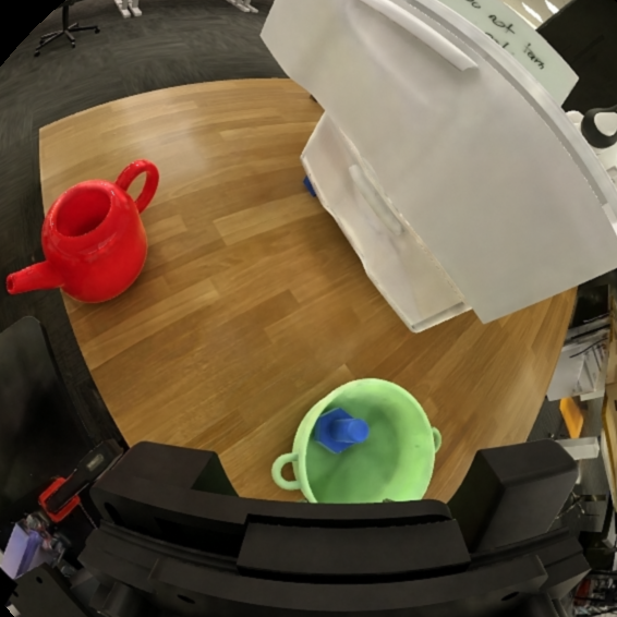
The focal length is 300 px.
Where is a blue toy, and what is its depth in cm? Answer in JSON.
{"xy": [329, 434], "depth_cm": 29.1}
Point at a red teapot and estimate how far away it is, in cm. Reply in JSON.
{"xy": [91, 241], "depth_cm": 17.2}
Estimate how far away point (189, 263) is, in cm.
29.1
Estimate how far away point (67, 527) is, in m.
0.142
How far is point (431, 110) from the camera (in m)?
0.090
